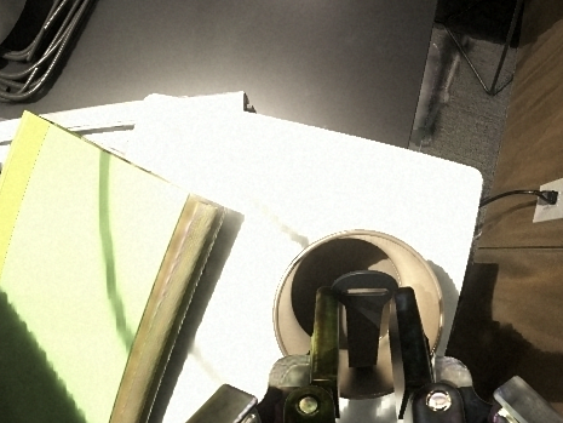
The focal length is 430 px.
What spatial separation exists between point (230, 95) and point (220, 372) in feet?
0.511

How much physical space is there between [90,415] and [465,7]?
56.38 inches

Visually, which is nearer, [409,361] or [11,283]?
[409,361]

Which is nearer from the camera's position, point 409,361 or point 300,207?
point 409,361

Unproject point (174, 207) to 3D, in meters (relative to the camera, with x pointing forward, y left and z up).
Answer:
(0.183, 0.046, 0.001)

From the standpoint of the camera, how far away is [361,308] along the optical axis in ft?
0.459

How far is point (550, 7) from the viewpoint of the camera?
0.913 m

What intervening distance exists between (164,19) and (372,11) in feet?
0.537

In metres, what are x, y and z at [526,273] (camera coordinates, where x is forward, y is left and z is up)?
(0.757, -0.487, -0.128)

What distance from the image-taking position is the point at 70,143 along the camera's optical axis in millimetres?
209

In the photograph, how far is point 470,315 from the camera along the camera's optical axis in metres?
1.024

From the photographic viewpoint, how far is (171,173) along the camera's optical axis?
0.234 meters

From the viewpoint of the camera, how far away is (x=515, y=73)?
45.34 inches

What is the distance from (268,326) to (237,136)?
4.06 inches

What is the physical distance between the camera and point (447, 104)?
1.183 metres

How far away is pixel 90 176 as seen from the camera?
7.92 inches

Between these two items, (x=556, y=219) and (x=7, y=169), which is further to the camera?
(x=556, y=219)
